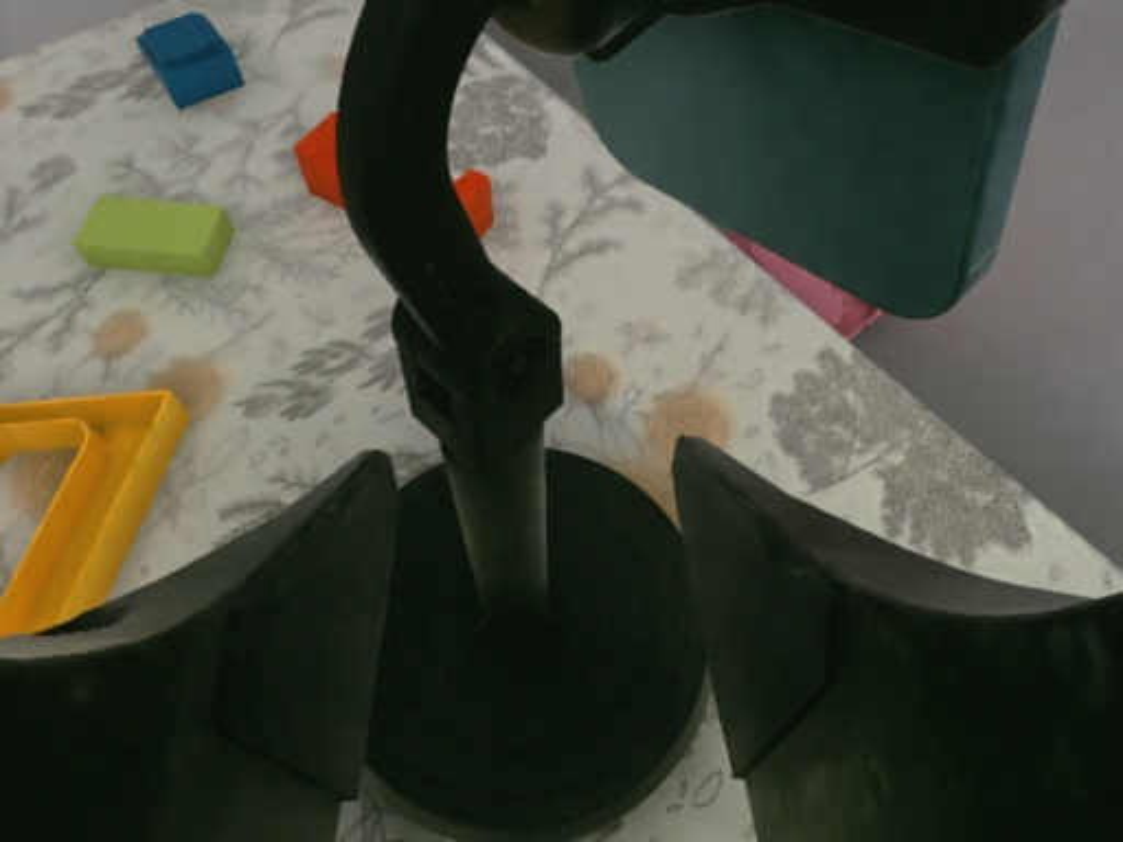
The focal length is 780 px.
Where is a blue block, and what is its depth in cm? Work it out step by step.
Pixel: (196, 80)
Edges: (155, 76), (225, 41)
Size in the image = √((225 - 155)² + (76 - 41)²) = 78 px
Actual size ≈ 3.5 cm
Distance from the camera = focal length × actual size / size in the image = 780 × 3.5 / 78 = 35.0 cm
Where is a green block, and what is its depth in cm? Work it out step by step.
Pixel: (176, 235)
Edges: (150, 271), (157, 199)
Size in the image = √((157 - 150)² + (271 - 199)²) = 72 px
Actual size ≈ 2.9 cm
Distance from the camera = focal length × actual size / size in the image = 780 × 2.9 / 72 = 31.4 cm
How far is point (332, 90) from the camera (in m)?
0.357
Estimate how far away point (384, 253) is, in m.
0.078
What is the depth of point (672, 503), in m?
0.254
